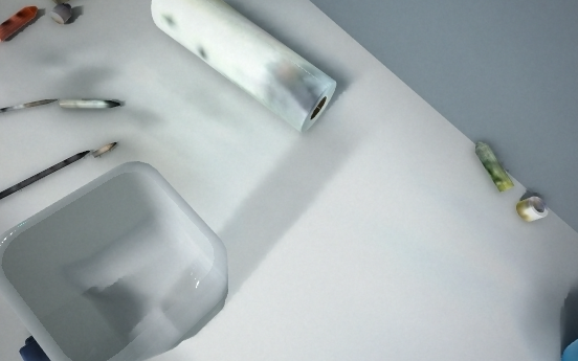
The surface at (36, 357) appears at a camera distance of 285 mm.
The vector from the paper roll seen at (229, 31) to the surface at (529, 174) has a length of 592 mm.
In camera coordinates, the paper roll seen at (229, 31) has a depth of 469 mm.
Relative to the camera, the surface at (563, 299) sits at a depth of 478 mm.
